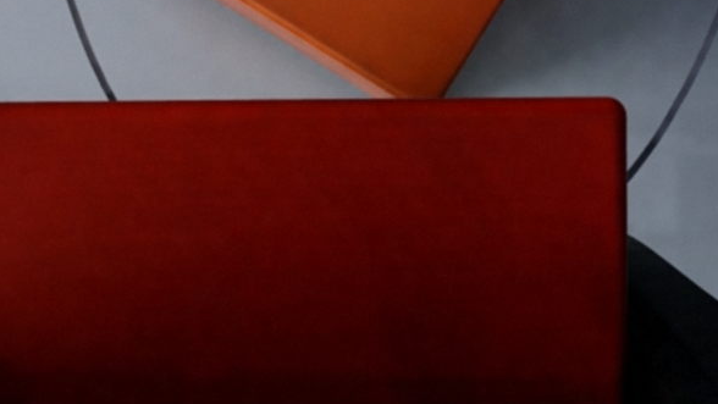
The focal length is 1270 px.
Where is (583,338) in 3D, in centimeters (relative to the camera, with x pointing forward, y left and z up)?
(8.6, -1.5, -0.9)

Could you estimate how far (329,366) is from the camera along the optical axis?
3.38 inches

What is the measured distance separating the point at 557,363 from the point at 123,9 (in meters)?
0.144

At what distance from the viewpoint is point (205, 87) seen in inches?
8.39

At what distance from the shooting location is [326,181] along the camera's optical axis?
0.085 m

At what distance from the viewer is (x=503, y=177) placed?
0.086m

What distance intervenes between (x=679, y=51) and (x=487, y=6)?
6.1 cm

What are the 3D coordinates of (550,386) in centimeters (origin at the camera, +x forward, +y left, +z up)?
(8.6, -1.3, -1.3)

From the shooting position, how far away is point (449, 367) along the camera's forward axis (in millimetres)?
86

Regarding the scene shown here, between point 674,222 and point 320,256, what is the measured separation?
13.8 centimetres

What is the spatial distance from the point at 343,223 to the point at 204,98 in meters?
0.131

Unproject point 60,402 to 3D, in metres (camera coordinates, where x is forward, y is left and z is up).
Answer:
(0.086, 0.020, -0.014)

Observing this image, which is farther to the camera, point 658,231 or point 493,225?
point 658,231

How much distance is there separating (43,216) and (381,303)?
2.3cm

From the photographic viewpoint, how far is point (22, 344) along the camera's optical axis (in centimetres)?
8.5

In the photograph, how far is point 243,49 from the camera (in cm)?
21.3

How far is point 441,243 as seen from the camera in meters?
0.086

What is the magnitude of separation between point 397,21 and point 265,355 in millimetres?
84

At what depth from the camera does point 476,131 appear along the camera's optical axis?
3.36 inches
